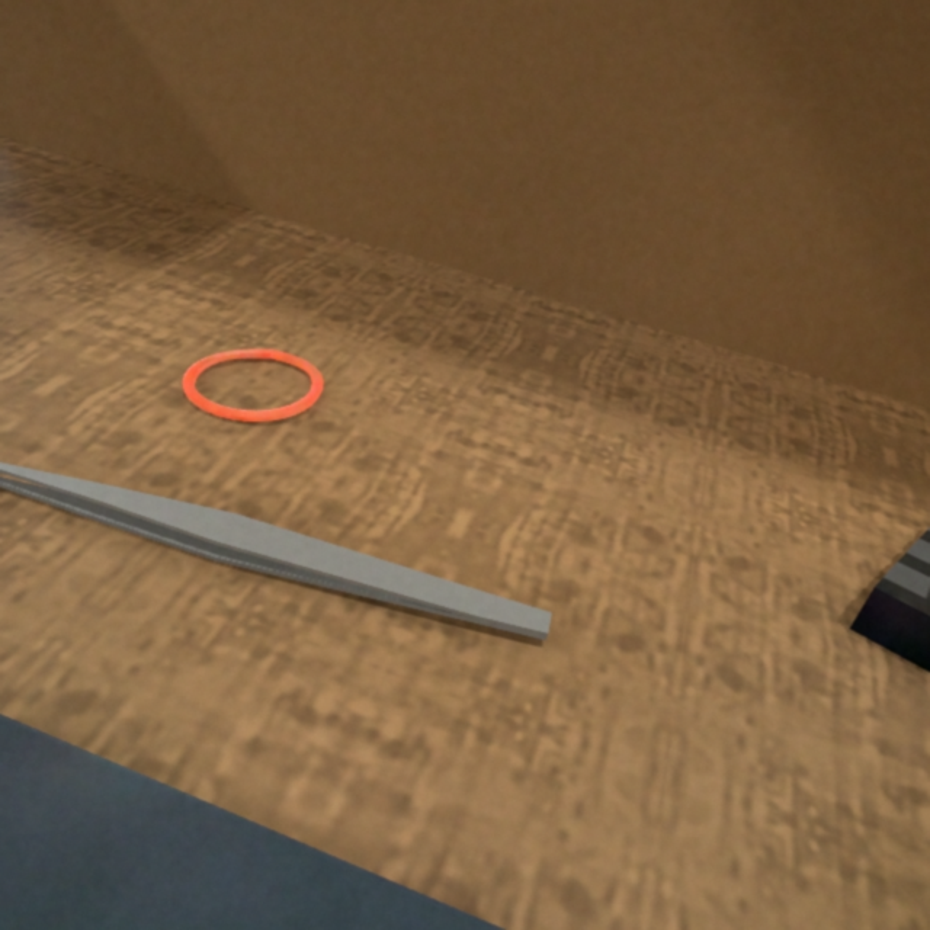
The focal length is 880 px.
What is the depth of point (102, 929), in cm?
10.6
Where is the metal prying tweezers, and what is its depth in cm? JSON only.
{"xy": [300, 555], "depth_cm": 16.4}
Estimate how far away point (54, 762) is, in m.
0.122
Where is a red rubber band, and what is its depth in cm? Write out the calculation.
Pixel: (316, 393)
Edge pixels: (183, 385), (322, 385)
Size in pixels = 322 − 183 = 139 px
Physical size ≈ 3.3 cm
Distance from the camera = focal length × physical size / size in pixels = 880 × 3.3 / 139 = 20.9 cm
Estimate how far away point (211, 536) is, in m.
0.163
